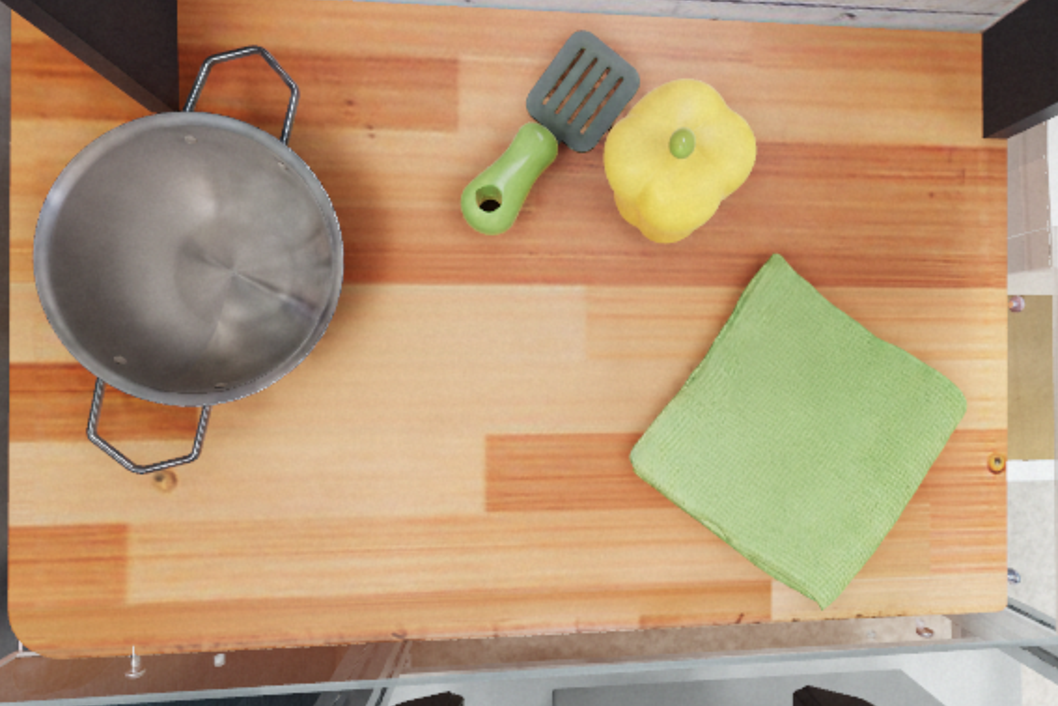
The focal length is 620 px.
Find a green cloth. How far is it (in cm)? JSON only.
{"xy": [790, 387], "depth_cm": 25.2}
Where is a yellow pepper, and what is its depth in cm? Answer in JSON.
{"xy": [691, 167], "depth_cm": 19.7}
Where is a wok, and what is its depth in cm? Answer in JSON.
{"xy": [167, 240], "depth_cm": 23.4}
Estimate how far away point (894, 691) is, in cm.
57.1
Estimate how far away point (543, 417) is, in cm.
24.9
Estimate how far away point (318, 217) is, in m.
0.228
